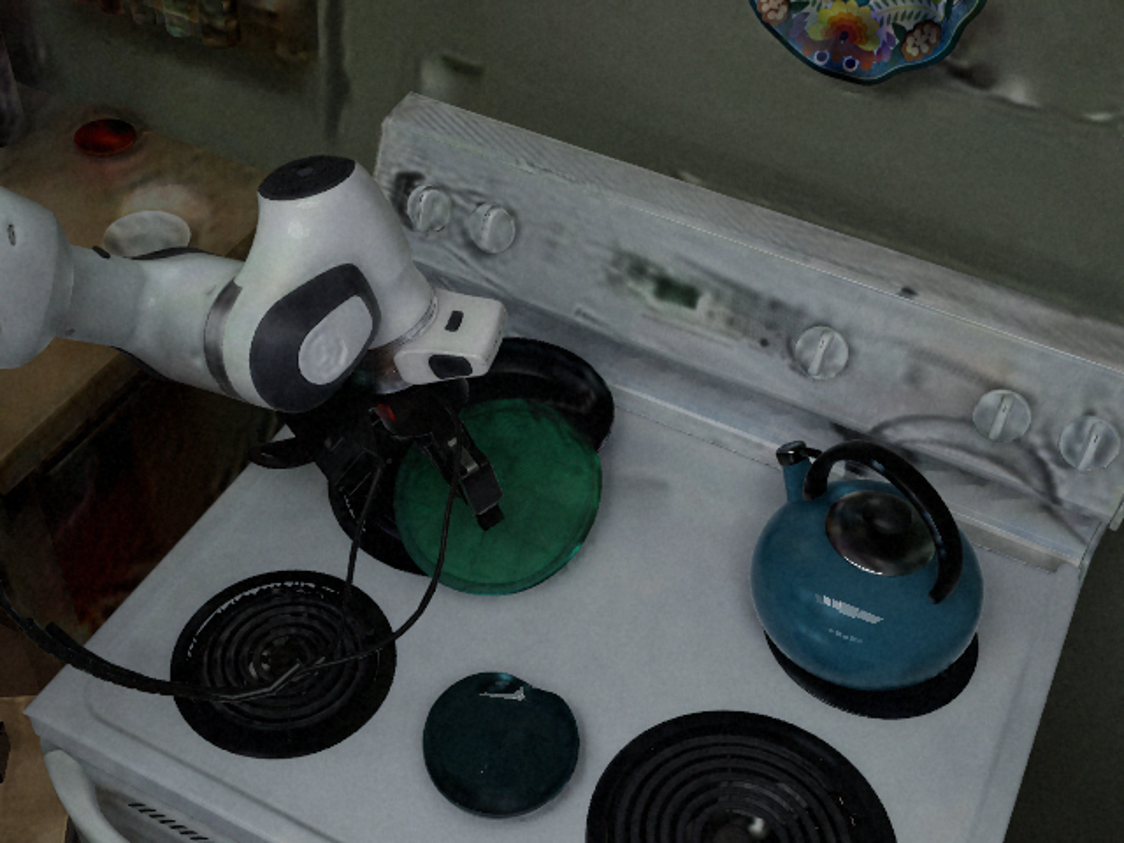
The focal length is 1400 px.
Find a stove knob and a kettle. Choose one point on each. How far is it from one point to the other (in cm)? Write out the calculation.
Stove knob: pixel (436, 204), depth ≈ 134.5 cm
Kettle: pixel (864, 524), depth ≈ 116.8 cm
Offset in the image plane ≈ 47.6 cm
Depth offset = 134.5 - 116.8 = 17.7 cm
Total distance = sqrt(offset in the image plane^2 + depth offset^2) = sqrt(47.6^2 + 17.7^2) = 50.8 cm
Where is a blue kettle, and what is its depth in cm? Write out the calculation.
Pixel: (919, 626)
Edges: (842, 686), (898, 455)
Size in pixels = sqrt((898 - 842)^2 + (686 - 455)^2) = 238 px
True size ≈ 20.2 cm
Depth = focal length * true size / size in pixels = 1400 * 20.2 / 238 = 118.8 cm
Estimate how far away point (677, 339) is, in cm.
130.0
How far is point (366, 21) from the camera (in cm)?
146.7
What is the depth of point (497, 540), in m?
1.27
